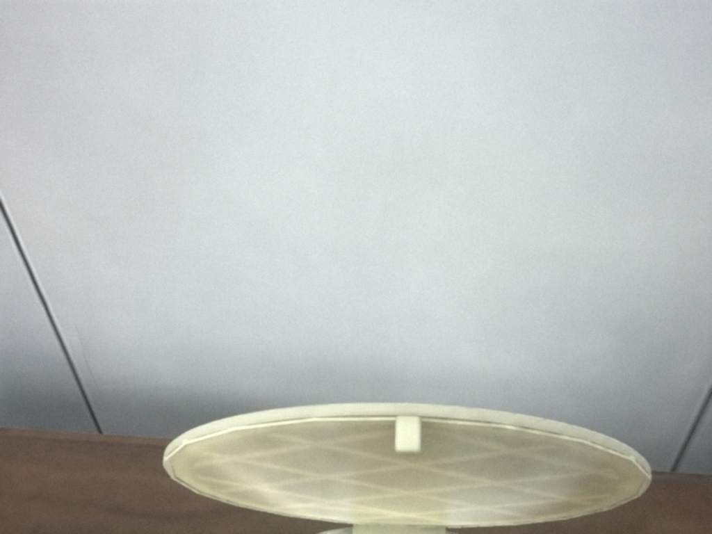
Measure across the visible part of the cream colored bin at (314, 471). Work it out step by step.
Actual size ≈ 9.5 cm
Edge pixels: (164, 468), (650, 468)
Size in pixels = 650 - 164 = 486 px
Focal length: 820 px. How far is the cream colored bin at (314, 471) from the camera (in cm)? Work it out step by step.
Depth = focal length * actual size / size in pixels = 820 * 9.5 / 486 = 16.0 cm
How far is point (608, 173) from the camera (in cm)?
37.0
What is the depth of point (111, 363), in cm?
53.8
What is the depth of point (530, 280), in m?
0.426
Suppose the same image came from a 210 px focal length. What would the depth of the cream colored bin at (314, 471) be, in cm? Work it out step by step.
Depth = focal length * actual size / size in pixels = 210 * 9.5 / 486 = 4.1 cm
